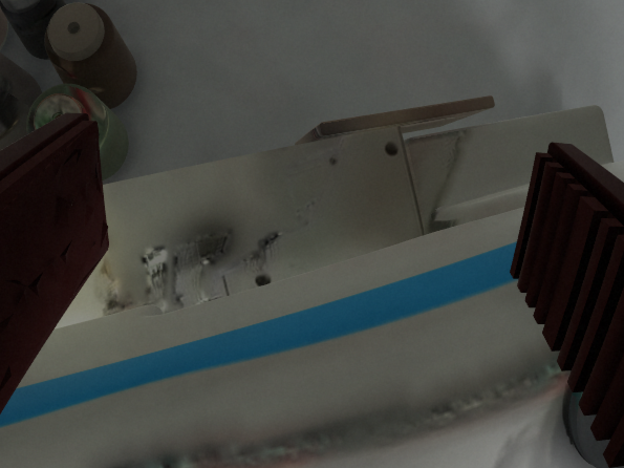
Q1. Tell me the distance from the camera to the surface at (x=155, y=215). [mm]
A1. 303 millimetres

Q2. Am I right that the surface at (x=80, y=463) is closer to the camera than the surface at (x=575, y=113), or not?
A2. Yes

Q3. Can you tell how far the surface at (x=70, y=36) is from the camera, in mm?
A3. 278 millimetres

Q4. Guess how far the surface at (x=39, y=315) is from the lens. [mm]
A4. 60 millimetres

